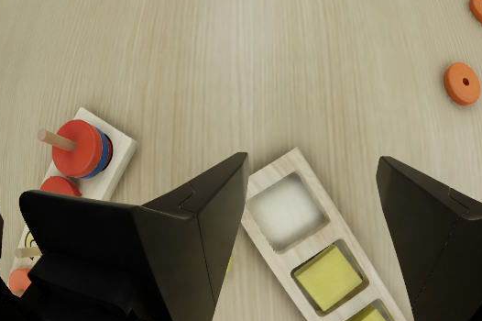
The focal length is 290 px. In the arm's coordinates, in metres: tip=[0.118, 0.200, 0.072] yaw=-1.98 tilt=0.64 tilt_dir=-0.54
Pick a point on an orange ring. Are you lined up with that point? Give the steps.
Orange ring: pixel (458, 77)
Spot straight below the gripper: (290, 181)
Gap right in the picture ≈ 0.140 m
Gap up in the picture ≈ 0.085 m
Picture right, in the arm's axes = (cos(yaw), sin(yaw)) = (cos(-1.98), sin(-1.98)) = (-0.398, -0.917)
Picture up, in the arm's axes = (-sin(yaw), cos(yaw)) = (0.917, -0.398)
Move = gap right · picture right + gap up · picture up = 0.140 · (-0.398, -0.917) + 0.085 · (0.917, -0.398) = (0.022, -0.162) m
New position = tip + move = (0.118, 0.200) + (0.022, -0.162) = (0.140, 0.038) m
Distance to move = √(0.022² + (-0.162)²) = 0.163 m
Lined up (within 0.02 m)? 0.163 ≥ 0.02, so no
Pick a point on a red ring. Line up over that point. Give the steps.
Red ring: pixel (82, 130)
Spot straight below the gripper: (290, 181)
Gap right in the picture ≈ -0.133 m
Gap up in the picture ≈ 0.021 m
Picture right, in the arm's axes = (cos(yaw), sin(yaw)) = (cos(-1.98), sin(-1.98)) = (-0.398, -0.917)
Picture up, in the arm's axes = (-sin(yaw), cos(yaw)) = (0.917, -0.398)
Move = gap right · picture right + gap up · picture up = -0.133 · (-0.398, -0.917) + 0.021 · (0.917, -0.398) = (0.072, 0.114) m
New position = tip + move = (0.118, 0.200) + (0.072, 0.114) = (0.190, 0.314) m
Distance to move = √(0.072² + 0.114²) = 0.135 m
Lined up already (within 0.02 m)? 0.135 ≥ 0.02, so no
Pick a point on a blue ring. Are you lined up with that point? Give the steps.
Blue ring: pixel (105, 149)
Spot straight below the gripper: (290, 181)
Gap right in the picture ≈ -0.122 m
Gap up in the picture ≈ 0.012 m
Picture right, in the arm's axes = (cos(yaw), sin(yaw)) = (cos(-1.98), sin(-1.98)) = (-0.398, -0.917)
Picture up, in the arm's axes = (-sin(yaw), cos(yaw)) = (0.917, -0.398)
Move = gap right · picture right + gap up · picture up = -0.122 · (-0.398, -0.917) + 0.012 · (0.917, -0.398) = (0.060, 0.107) m
New position = tip + move = (0.118, 0.200) + (0.060, 0.107) = (0.178, 0.307) m
Distance to move = √(0.060² + 0.107²) = 0.123 m
Lined up (within 0.02 m)? 0.123 ≥ 0.02, so no
